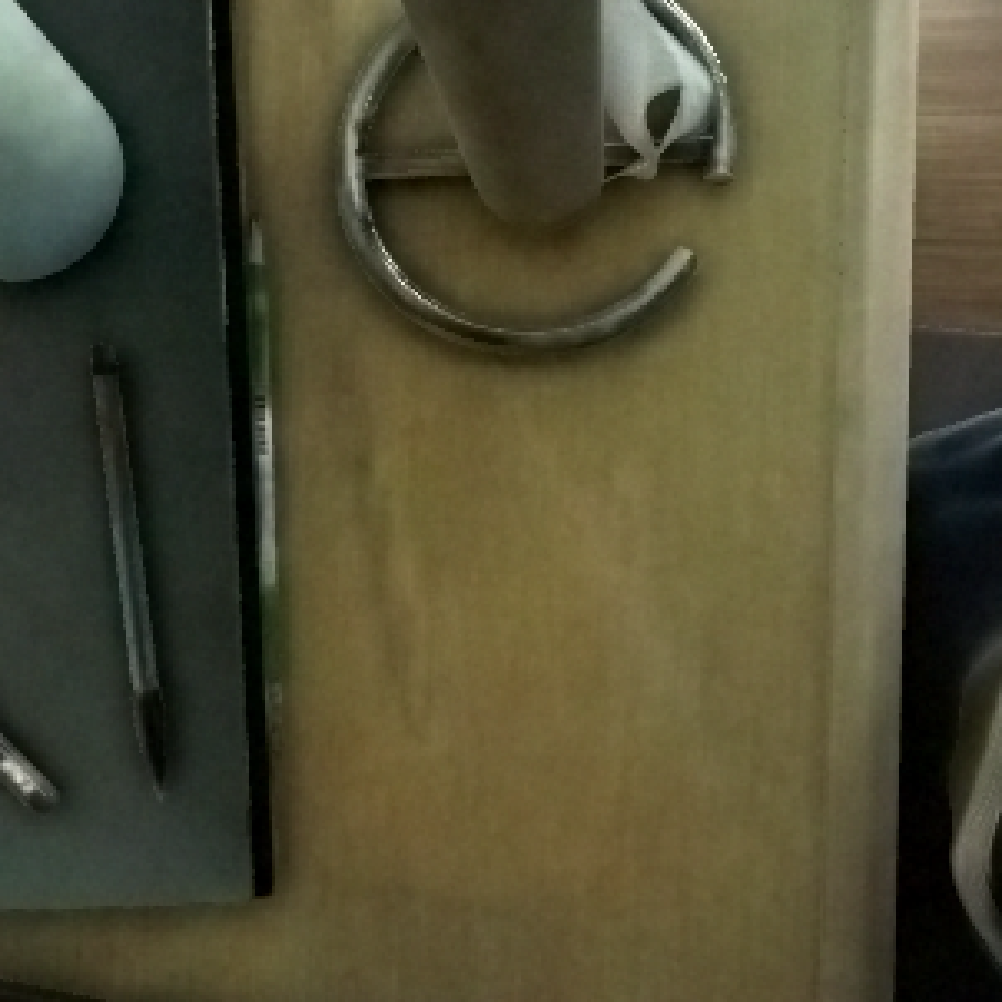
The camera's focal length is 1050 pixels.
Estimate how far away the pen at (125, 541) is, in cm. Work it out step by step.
Real span ≈ 14.8 cm
Edges: (99, 345), (160, 798)
Span in the image = √((160 - 99)² + (798 - 345)²) = 457 px
Depth = focal length × real span / span in the image = 1050 × 14.8 / 457 = 34.0 cm
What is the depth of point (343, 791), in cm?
35.5
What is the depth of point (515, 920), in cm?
34.5
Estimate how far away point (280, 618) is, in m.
0.361
